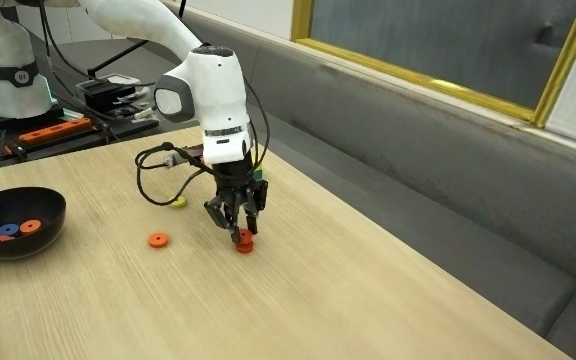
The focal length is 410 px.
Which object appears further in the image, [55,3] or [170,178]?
[170,178]

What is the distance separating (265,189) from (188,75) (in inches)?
10.26

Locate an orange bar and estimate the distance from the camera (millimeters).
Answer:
(28, 140), 1094 millimeters

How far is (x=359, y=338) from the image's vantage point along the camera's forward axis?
2.147 feet

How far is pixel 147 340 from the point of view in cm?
61.9

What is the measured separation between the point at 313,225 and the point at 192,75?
0.412 m

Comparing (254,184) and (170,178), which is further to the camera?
(170,178)

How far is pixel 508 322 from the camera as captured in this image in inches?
27.93

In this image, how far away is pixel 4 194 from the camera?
2.621ft

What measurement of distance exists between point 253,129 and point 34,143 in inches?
28.61

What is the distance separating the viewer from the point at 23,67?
1093mm

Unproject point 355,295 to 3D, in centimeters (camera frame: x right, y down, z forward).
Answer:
(12.0, 20.6, 73.3)

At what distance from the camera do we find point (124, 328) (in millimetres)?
632

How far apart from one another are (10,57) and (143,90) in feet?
1.344

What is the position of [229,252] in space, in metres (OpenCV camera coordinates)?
(-0.115, 0.142, 0.799)

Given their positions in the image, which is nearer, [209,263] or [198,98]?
[198,98]

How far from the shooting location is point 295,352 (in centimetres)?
62.2

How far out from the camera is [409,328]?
0.679 metres
